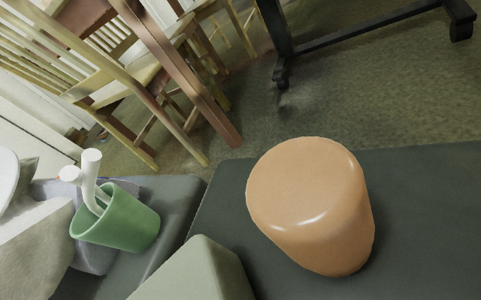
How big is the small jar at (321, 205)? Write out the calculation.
Real size ≈ 7.6 cm
Endpoints: (264, 153), (371, 251)
Size in pixels = √((371 − 264)² + (251 − 153)²) = 145 px
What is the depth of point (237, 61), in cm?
167.0
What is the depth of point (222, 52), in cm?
198.6
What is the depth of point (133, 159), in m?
1.483
